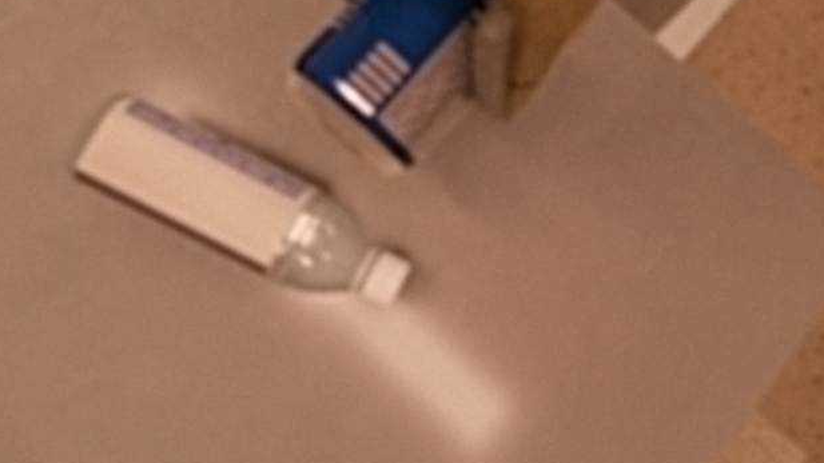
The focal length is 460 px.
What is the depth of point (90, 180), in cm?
24.8
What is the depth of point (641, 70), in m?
0.340
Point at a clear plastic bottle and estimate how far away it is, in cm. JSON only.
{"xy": [172, 174], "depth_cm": 24.9}
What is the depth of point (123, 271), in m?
0.298
